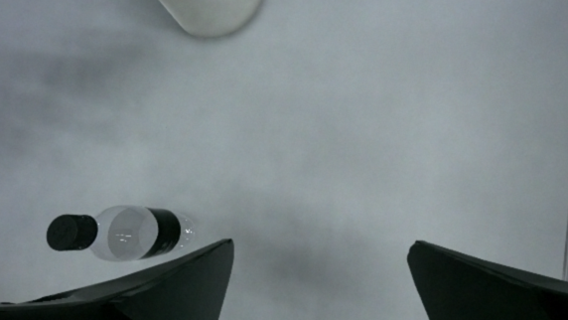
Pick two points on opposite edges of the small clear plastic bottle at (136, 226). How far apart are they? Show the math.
Real size ≈ 5.6 cm
Edges: (136, 205), (136, 260)
Size in the image = 260 − 205 = 55 px
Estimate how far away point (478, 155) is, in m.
0.321
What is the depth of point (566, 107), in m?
0.318
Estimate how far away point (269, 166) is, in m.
0.356
